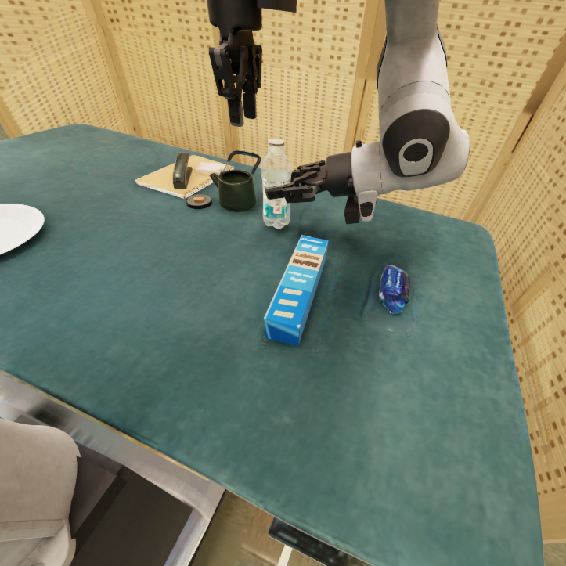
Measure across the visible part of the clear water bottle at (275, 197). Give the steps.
Real size ~ 14.5 cm
Endpoints: (275, 155), (275, 228)
Apparent size = 228 - 155 = 73 px
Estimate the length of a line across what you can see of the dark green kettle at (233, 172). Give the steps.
Real size ~ 15.0 cm
Endpoints: (230, 211), (236, 150)
Apparent size = sqrt((236 - 230)**2 + (211 - 150)**2) = 61 px
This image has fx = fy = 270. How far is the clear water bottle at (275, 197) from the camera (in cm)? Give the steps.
Depth = focal length * real size / apparent size = 270 * 14.5 / 73 = 53.6 cm
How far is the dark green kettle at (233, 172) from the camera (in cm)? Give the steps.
Depth = focal length * real size / apparent size = 270 * 15.0 / 61 = 66.4 cm
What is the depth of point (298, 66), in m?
0.817
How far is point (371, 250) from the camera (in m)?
0.585
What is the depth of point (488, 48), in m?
0.659
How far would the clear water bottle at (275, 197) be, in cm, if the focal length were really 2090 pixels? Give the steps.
Depth = focal length * real size / apparent size = 2090 * 14.5 / 73 = 415.1 cm
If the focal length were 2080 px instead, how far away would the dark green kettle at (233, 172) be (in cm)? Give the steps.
Depth = focal length * real size / apparent size = 2080 * 15.0 / 61 = 511.5 cm
